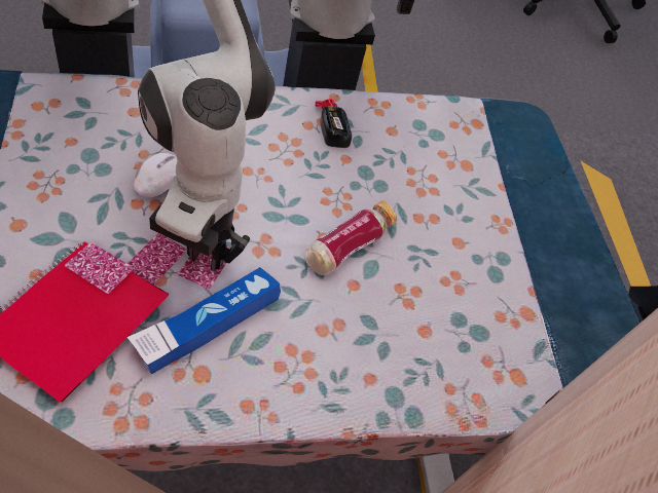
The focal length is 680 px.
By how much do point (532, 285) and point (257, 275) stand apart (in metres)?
0.480

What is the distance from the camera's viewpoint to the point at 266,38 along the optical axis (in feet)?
8.394

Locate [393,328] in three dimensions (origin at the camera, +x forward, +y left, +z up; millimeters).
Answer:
(1074, -102, -130)

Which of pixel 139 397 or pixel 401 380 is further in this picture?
pixel 401 380

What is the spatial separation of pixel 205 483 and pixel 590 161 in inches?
69.11

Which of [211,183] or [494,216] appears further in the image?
[494,216]

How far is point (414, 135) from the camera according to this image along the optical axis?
1.334 m

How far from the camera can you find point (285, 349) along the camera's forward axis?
102.0 cm

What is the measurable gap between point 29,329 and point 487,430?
67.6 cm

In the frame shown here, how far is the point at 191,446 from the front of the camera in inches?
36.08

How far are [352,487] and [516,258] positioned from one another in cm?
77.3

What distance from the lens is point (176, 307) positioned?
102.9cm

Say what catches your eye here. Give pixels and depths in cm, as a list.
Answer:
- playing card [93,268]: 102.2 cm
- red spiral notebook [44,333]: 95.1 cm
- black bottle [332,138]: 125.1 cm

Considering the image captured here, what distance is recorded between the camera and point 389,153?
1.294 metres

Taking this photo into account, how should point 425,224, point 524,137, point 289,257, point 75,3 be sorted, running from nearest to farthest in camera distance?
point 289,257, point 425,224, point 75,3, point 524,137

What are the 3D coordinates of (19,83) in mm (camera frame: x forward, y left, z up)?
(1232, 563, 296)

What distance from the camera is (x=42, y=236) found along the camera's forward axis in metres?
1.059

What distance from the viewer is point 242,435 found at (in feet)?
3.065
